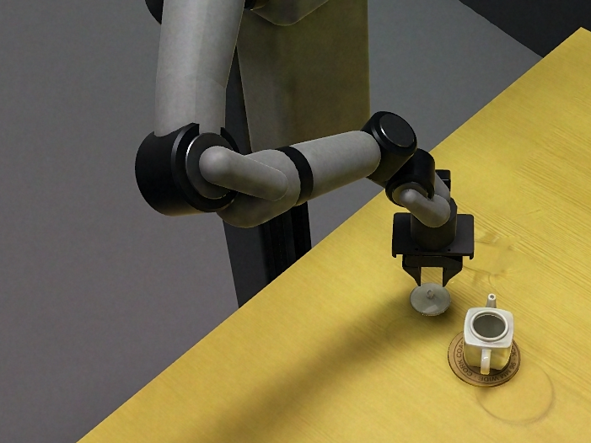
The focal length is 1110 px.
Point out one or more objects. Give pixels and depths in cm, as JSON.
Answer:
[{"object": "gray teapot lid", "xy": [425, 301], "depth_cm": 147.1}]

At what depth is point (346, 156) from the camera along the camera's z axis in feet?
3.91

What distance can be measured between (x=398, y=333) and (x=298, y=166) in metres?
0.40

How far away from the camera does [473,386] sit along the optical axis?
1396mm

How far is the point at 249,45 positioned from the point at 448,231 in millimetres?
333

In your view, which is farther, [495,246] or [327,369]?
[495,246]

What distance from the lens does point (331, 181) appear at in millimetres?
1179

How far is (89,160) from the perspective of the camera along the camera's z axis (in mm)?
2758

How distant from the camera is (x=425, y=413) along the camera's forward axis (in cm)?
137.5

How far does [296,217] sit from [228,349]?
0.40 metres

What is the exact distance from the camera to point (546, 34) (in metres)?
2.84

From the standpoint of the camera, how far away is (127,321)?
241.9cm

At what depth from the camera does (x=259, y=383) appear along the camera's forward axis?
1423 millimetres

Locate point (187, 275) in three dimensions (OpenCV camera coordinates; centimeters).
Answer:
(-24.1, 12.2, 249.2)

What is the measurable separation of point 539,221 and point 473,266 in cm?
12.9

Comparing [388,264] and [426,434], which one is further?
[388,264]

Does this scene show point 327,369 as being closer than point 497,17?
Yes

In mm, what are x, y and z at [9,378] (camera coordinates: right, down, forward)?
(-597, 330, 2340)
